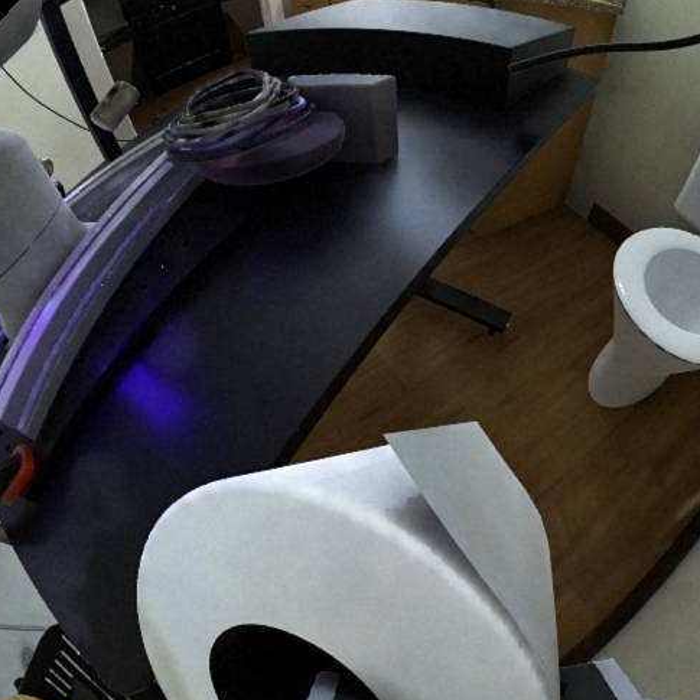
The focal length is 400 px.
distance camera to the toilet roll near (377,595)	5.4 cm
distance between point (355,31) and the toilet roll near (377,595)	61.7 cm
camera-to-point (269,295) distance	28.6 cm
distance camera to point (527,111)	41.8 cm
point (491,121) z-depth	40.2 cm
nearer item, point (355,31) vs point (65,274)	point (65,274)
